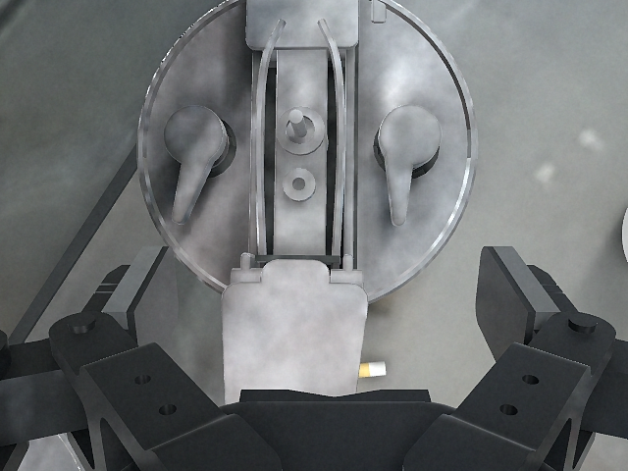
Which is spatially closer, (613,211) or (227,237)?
(227,237)

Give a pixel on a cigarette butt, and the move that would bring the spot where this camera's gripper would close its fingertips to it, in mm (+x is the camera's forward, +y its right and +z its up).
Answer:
(371,368), offset (162, 26, -59)

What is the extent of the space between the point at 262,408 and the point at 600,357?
0.194ft

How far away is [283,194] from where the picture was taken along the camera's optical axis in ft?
0.65

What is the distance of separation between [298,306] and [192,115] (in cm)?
6.9

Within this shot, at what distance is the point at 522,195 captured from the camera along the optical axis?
13.50 inches

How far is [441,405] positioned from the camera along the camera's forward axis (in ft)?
0.33

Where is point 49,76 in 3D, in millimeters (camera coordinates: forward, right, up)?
(249, -103, 62)

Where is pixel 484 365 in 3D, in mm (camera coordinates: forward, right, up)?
(337, 90, -68)

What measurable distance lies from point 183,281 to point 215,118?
16.8 centimetres

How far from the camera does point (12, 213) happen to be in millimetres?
282

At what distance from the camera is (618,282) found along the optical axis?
0.34 meters

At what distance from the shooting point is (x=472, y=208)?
34.4 centimetres

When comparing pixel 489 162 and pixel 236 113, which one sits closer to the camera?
pixel 236 113

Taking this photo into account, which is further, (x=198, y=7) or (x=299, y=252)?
(x=198, y=7)

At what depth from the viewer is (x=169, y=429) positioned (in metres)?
0.09

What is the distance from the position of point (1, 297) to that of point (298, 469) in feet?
0.90

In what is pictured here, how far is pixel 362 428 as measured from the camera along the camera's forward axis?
96 millimetres
